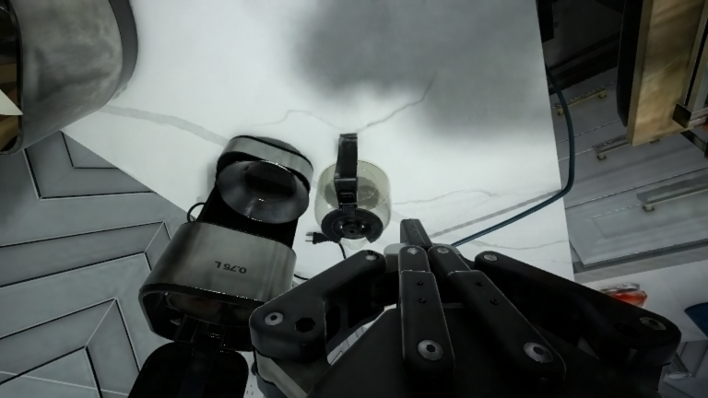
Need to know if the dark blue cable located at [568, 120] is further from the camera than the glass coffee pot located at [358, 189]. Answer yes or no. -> Yes
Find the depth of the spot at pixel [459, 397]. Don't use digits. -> Sixty-three millimetres
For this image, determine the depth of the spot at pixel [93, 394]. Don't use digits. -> Three hundred sixty-eight millimetres
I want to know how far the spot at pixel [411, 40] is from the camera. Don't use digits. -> Three hundred thirty millimetres
